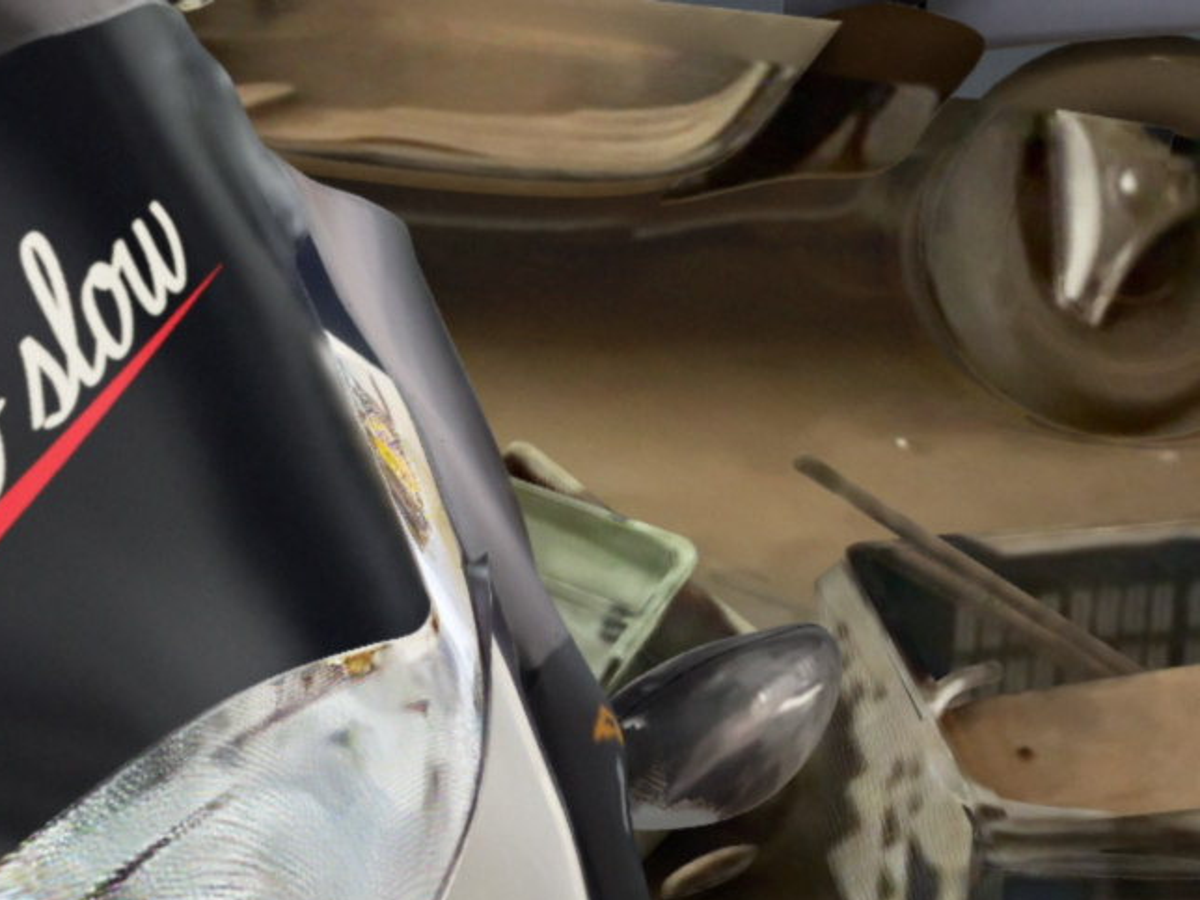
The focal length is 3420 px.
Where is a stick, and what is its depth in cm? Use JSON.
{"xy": [977, 571], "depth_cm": 264.3}
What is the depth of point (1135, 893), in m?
2.396
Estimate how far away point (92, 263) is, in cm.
88.8
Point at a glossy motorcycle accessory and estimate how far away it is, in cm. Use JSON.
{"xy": [705, 709], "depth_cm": 109.8}
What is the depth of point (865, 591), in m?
2.668
